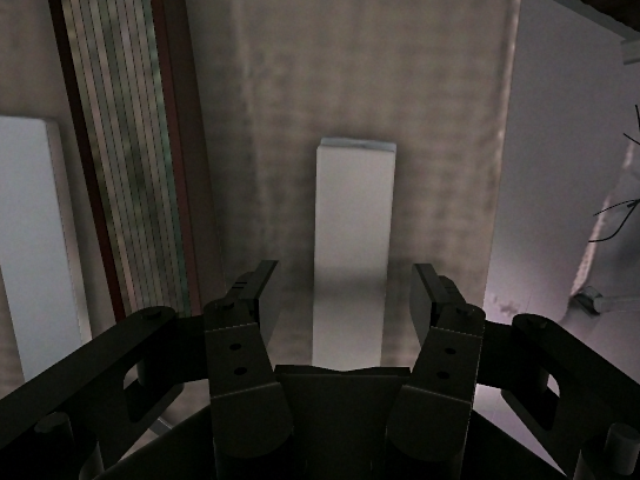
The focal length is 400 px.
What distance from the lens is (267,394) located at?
69 millimetres

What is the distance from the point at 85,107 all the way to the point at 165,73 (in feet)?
0.09

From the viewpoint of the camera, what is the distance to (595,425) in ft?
0.25

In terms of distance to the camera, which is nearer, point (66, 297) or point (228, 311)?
point (228, 311)

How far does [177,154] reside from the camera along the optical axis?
13.9 cm

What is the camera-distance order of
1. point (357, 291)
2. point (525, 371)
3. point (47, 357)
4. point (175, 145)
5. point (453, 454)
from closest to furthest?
point (453, 454), point (525, 371), point (175, 145), point (357, 291), point (47, 357)

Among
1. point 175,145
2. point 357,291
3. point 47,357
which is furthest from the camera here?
point 47,357

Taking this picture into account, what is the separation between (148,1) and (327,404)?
0.428 ft

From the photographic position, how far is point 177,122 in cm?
13.6

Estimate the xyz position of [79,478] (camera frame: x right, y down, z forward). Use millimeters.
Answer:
(-41, 41, 73)

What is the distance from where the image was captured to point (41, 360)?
7.42 inches

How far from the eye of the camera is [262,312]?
130 mm

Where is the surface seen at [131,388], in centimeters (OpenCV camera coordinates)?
(-5.1, 4.1, 11.3)

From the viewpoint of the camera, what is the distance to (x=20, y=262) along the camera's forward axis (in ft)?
0.57

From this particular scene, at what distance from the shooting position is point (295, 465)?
0.06m

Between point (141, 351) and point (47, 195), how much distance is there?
0.334 ft

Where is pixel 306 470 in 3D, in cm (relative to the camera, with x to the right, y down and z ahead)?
(-0.2, 3.7, 6.4)

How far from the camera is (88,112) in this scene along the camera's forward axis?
134mm

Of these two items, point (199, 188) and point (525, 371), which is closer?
point (525, 371)

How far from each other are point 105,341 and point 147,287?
0.160 ft

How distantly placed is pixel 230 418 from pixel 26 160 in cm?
15.1

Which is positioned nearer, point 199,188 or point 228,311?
point 228,311

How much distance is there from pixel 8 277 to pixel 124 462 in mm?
149
